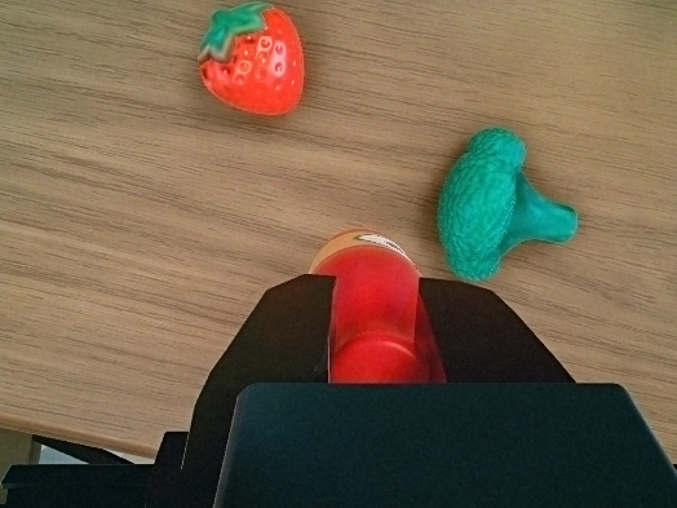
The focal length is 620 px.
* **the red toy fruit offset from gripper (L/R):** 1.2 in left
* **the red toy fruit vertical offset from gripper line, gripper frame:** 0.9 in up
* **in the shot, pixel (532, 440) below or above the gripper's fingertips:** Below
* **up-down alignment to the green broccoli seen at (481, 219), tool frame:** 1.1 in down
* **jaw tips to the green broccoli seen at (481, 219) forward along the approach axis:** 4.4 in
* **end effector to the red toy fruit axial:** 4.8 in
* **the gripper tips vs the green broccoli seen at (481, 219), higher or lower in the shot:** Lower
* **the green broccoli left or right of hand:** Right
